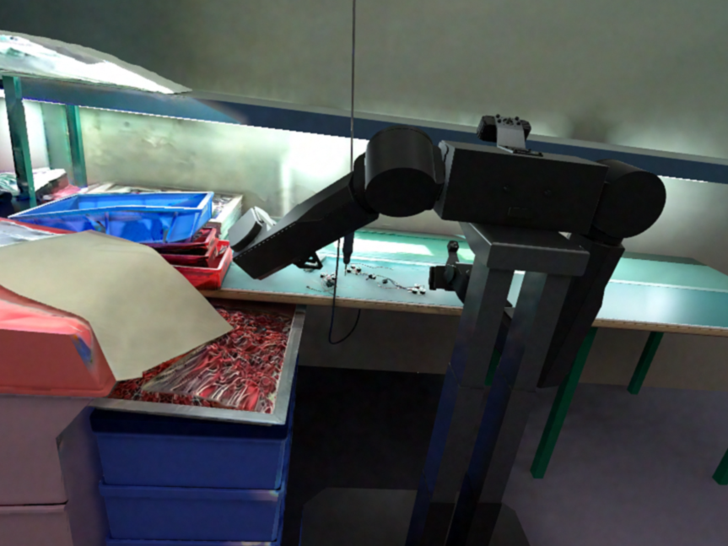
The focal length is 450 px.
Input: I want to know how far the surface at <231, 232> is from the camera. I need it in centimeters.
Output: Close to 101.2 cm.
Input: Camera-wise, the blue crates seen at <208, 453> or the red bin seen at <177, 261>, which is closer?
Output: The closer one is the blue crates.
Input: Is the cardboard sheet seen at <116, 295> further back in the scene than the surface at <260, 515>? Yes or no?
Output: No
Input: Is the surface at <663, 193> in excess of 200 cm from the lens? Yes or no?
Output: No
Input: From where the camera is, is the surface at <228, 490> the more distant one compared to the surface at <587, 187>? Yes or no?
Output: Yes
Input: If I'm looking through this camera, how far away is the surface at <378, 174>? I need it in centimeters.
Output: Estimated at 71.0 cm.
